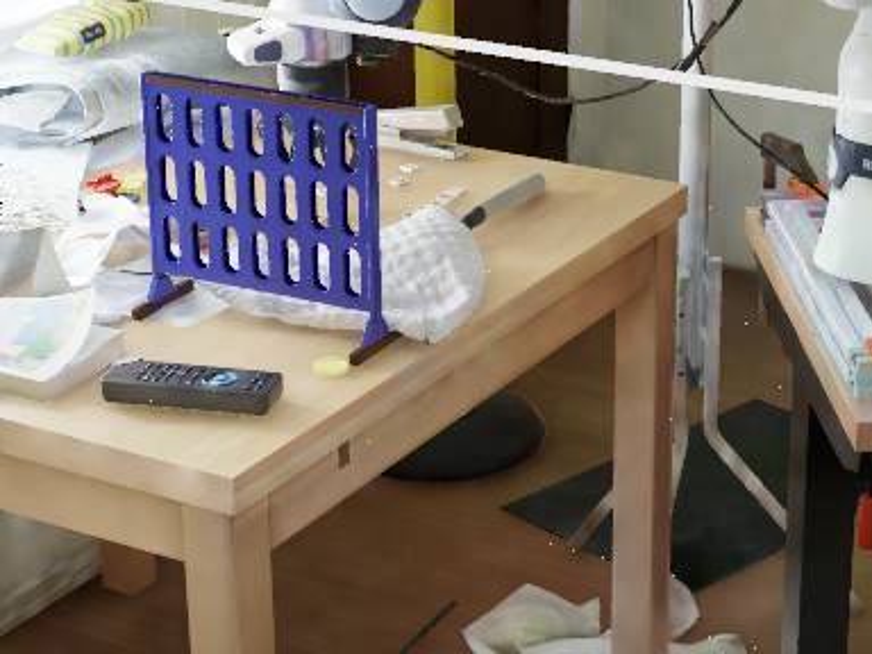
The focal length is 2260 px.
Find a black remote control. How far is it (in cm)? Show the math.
Position in the image: (230, 387)
Opposite edges: (100, 378), (281, 394)
Size in pixels = sqrt((281 - 100)^2 + (394 - 378)^2) = 182 px
Real size ≈ 16.6 cm
Depth = focal length * real size / size in pixels = 2260 * 16.6 / 182 = 206.1 cm
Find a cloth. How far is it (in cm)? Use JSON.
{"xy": [555, 611], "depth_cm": 313.1}
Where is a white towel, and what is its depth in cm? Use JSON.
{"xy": [441, 300], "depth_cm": 228.4}
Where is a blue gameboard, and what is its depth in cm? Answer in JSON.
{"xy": [246, 200], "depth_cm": 217.7}
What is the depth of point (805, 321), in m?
2.303
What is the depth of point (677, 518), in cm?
347.4
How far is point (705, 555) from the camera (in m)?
3.365
